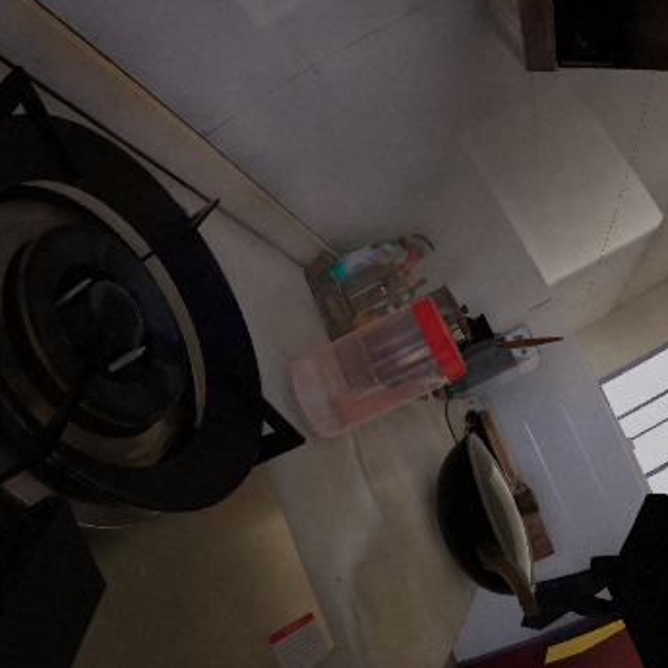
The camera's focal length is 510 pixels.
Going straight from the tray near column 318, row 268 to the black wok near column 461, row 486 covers 42.0 cm.
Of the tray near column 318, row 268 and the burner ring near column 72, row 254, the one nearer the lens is the burner ring.
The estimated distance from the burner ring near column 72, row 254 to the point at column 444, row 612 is 67.1 cm.
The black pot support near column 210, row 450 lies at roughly 29.2 cm from the camera.
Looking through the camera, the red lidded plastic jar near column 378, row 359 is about 52.2 cm away.
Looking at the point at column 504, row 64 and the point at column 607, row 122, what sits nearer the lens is the point at column 504, row 64.
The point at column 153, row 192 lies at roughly 34.4 cm from the camera.
